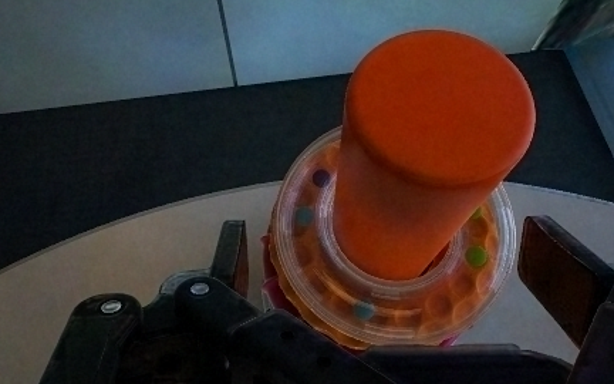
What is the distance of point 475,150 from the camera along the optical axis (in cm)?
10.4

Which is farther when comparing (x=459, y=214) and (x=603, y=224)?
(x=603, y=224)

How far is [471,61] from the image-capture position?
11.2cm

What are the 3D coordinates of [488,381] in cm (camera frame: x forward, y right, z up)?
(9.1, 3.1, -3.3)

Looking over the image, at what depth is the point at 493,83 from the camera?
4.32 inches

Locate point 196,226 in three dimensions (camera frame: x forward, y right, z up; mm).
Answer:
(301, -67, -21)

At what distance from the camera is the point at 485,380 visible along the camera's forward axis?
0.300 ft

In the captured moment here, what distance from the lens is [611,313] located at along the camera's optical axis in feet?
0.32

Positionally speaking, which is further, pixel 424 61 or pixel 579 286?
pixel 579 286

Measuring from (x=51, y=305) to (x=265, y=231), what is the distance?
128mm

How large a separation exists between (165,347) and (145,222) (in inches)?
8.08

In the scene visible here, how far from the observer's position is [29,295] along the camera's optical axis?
0.28m

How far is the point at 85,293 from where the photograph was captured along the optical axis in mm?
284

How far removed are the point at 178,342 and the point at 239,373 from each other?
2.0cm

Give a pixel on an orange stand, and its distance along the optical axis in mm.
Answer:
(422, 84), 109 mm

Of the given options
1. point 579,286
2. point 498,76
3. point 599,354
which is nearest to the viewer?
point 599,354

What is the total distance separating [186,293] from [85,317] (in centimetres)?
2.1

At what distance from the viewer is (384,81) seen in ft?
0.36
